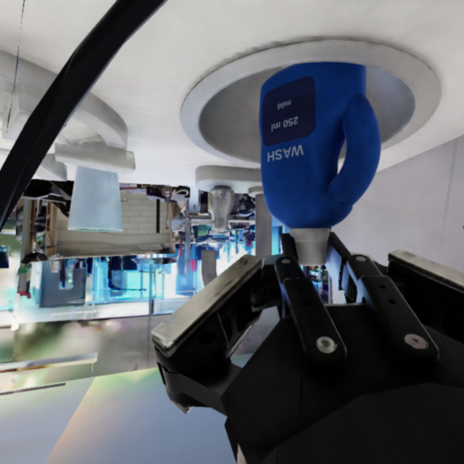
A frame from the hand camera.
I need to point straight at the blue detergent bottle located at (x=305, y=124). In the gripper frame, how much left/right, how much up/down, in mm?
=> 5 millimetres left, then 75 millimetres up.
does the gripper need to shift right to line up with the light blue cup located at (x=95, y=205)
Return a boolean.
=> False
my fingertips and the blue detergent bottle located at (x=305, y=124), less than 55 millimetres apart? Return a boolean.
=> False
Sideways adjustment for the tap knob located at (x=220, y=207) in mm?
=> 74 millimetres left.
